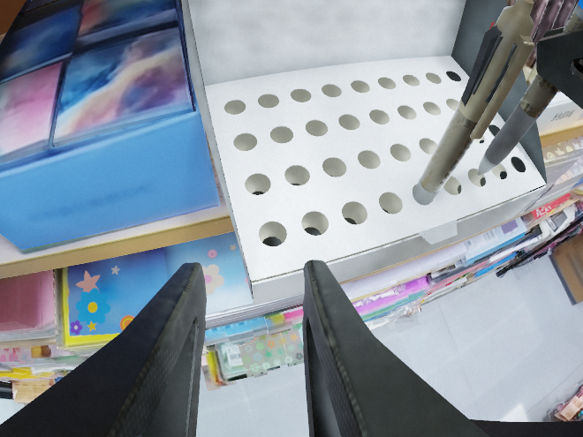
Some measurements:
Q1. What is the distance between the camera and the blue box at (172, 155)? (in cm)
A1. 14.2

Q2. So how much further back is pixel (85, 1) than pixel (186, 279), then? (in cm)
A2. 9.7

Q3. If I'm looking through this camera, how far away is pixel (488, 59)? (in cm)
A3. 7.9

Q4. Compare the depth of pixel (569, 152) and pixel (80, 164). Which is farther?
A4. pixel (569, 152)

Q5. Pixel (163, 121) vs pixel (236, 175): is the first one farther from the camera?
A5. nope

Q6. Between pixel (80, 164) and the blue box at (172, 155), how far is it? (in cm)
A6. 4.2

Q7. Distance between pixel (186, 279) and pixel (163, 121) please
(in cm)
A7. 7.2

